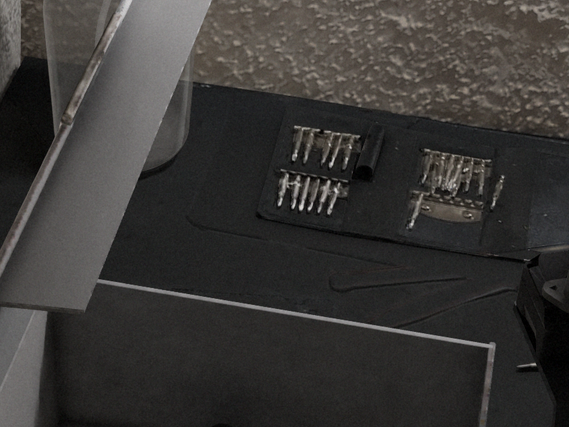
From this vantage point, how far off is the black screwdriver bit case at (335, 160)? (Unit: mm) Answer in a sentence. Seen from the camera, the black screwdriver bit case at (335, 160) lies at a depth of 958 millimetres.
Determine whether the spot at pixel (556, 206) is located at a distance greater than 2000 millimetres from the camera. No.
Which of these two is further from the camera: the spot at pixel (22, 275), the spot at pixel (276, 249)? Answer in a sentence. Measured from the camera, the farther of the spot at pixel (22, 275) and the spot at pixel (276, 249) is the spot at pixel (276, 249).
